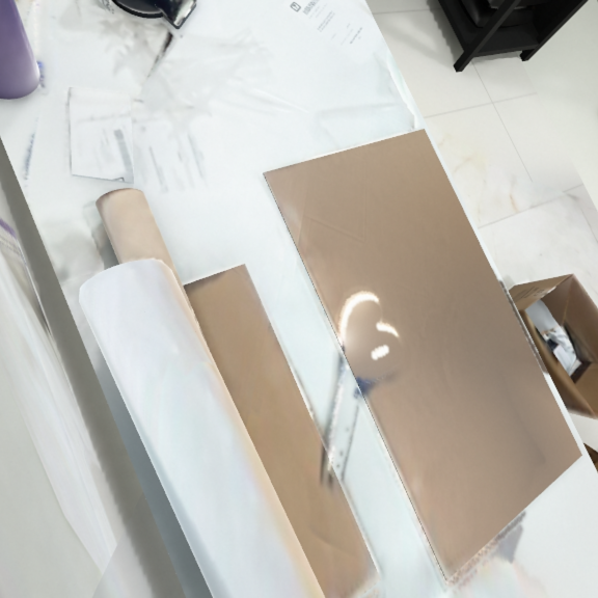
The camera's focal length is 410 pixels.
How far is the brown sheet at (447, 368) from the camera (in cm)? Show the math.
True span: about 55.3 cm
Edges: (348, 149), (514, 517)
Span in pixels = sqrt((514 - 348)^2 + (517 - 149)^2) = 404 px
Distance from the camera = focal length * true span / span in pixels = 410 * 55.3 / 404 = 56.1 cm
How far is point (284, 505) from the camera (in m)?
0.448
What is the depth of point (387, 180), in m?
0.602
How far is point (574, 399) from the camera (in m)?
1.547
